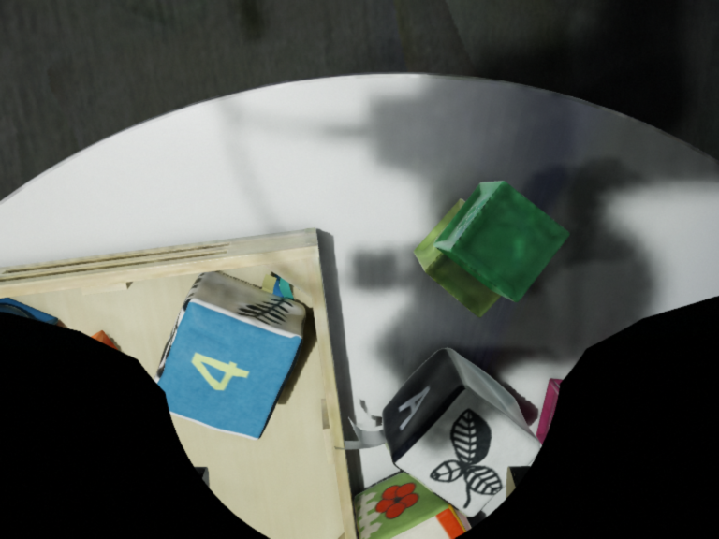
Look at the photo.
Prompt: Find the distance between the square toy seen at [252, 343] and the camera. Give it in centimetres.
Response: Its depth is about 45.6 centimetres.

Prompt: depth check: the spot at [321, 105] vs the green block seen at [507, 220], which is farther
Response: I'd go with the spot at [321, 105].

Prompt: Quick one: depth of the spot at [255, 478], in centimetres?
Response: I'd estimate 57.4 centimetres.

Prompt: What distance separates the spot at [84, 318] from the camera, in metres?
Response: It's 0.524 metres away.

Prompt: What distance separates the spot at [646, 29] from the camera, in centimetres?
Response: Somewhere near 123.2 centimetres.

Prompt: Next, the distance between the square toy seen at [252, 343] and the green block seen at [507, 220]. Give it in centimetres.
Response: I'd say 17.9 centimetres.

